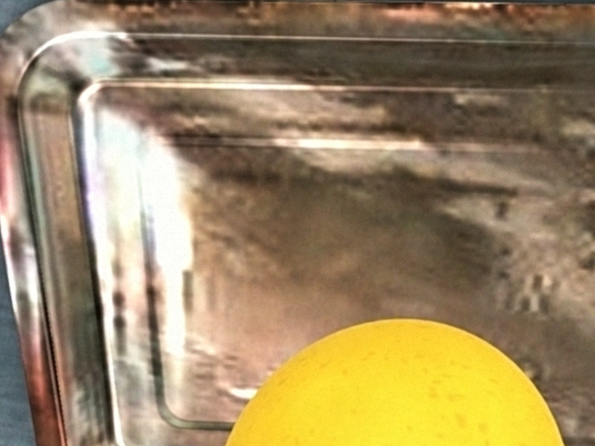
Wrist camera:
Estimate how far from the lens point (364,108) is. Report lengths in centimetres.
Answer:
19.1 centimetres, roughly.
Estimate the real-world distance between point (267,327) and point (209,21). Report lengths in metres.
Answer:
My estimate is 0.100 metres.
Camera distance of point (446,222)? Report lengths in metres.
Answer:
0.194 metres, roughly.
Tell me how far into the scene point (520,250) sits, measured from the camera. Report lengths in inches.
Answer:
Maybe 7.6 inches.
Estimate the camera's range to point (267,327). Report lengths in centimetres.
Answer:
The depth is 20.5 centimetres.
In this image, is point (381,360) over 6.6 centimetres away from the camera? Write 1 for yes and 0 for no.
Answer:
1
